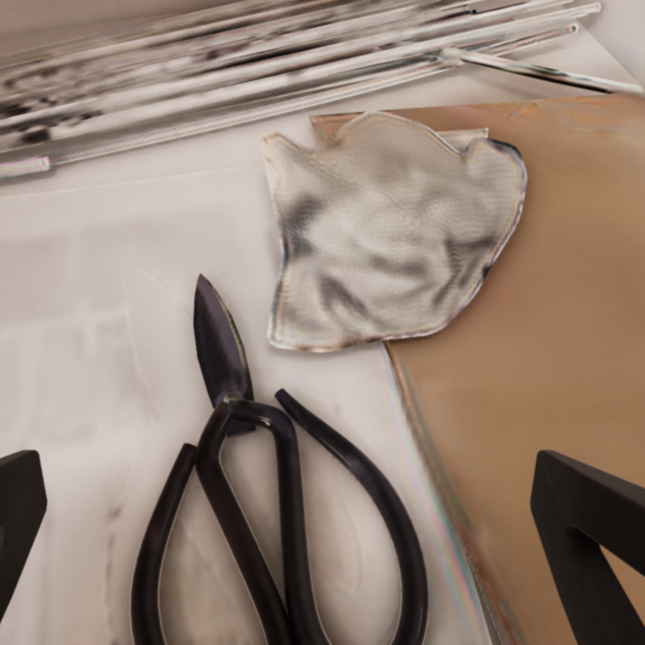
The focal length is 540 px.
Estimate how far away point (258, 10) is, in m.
0.35
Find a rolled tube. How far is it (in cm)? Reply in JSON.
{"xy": [211, 98], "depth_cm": 29.7}
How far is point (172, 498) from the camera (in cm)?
17.8
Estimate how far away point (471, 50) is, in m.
0.33
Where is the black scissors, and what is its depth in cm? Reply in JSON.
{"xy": [219, 381], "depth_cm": 20.3}
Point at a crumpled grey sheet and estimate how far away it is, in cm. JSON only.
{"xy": [368, 214], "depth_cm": 20.1}
